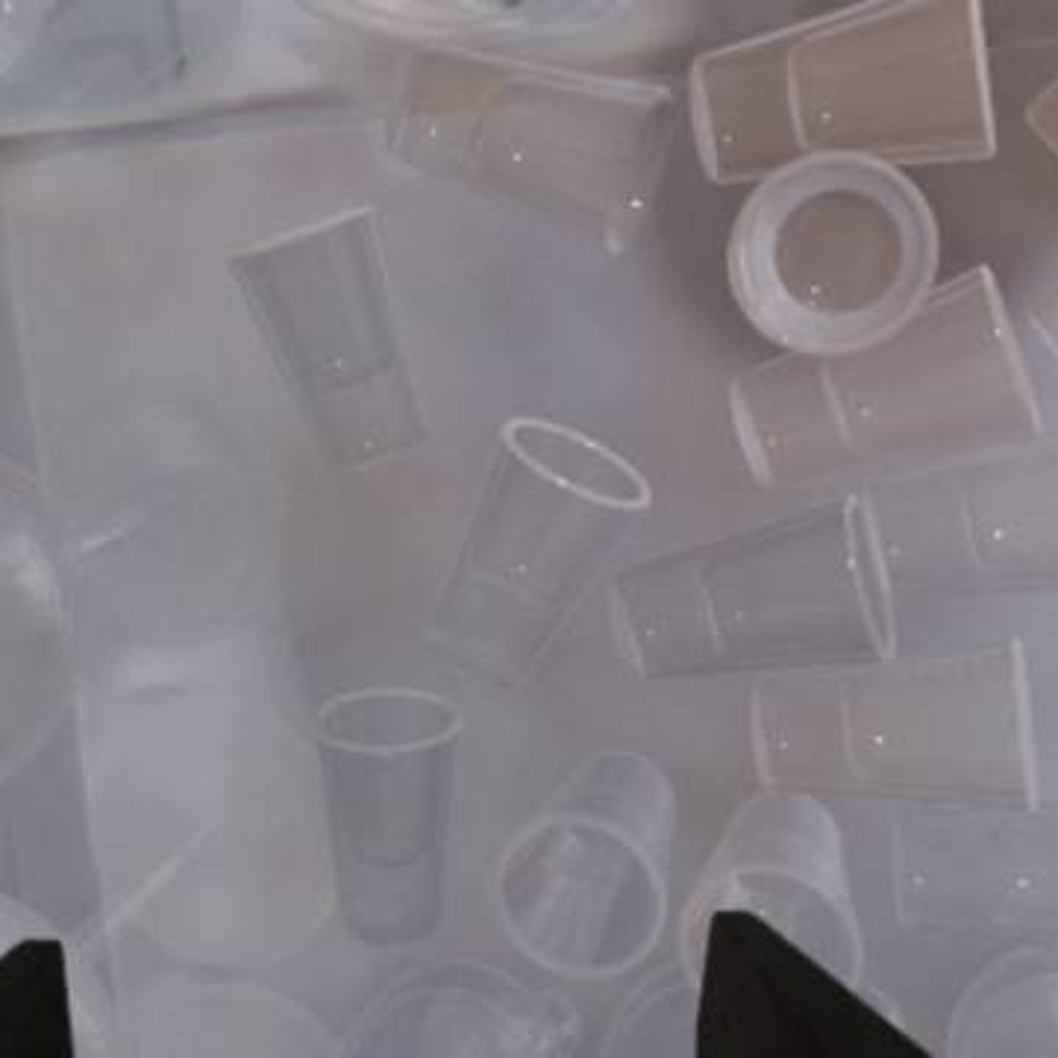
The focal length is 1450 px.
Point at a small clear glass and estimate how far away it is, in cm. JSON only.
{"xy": [354, 312], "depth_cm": 29.5}
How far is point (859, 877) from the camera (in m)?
0.312
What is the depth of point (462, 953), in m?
0.345
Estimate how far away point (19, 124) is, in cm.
34.2
